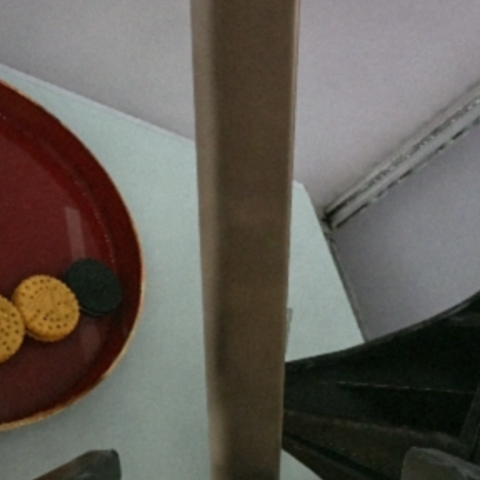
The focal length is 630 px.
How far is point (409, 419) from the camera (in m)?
0.21
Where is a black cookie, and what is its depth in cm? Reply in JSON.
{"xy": [85, 285], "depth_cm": 47.5}
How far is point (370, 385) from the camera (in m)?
0.21
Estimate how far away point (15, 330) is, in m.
0.41
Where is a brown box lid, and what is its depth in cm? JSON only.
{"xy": [250, 130], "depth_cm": 7.8}
